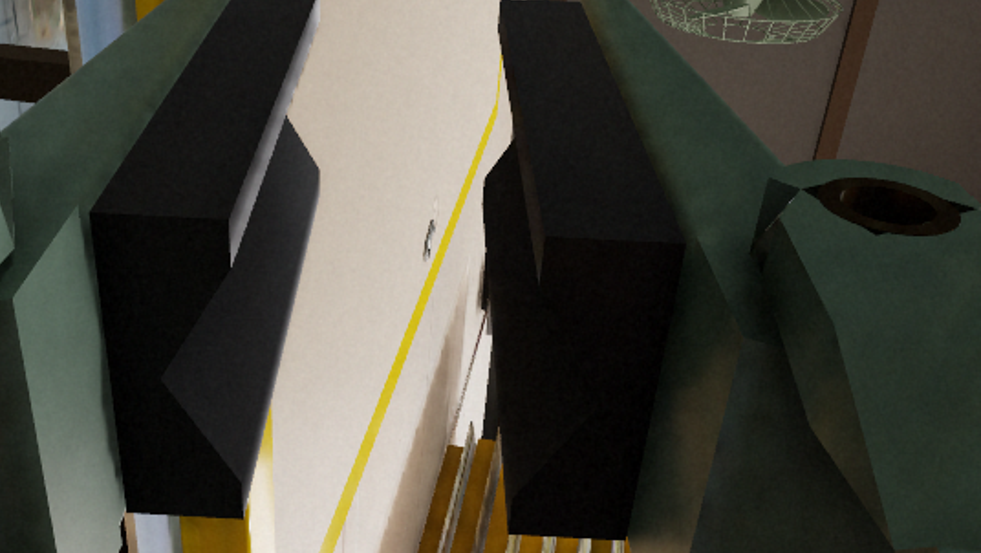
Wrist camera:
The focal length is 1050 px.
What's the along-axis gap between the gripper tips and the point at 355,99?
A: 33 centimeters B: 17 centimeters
B
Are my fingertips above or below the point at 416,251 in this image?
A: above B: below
A
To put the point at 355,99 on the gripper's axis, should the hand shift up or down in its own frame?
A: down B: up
A
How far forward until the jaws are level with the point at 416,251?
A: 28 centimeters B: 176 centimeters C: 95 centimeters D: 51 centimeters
A
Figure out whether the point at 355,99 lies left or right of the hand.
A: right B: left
B
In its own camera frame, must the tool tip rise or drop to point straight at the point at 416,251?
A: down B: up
A
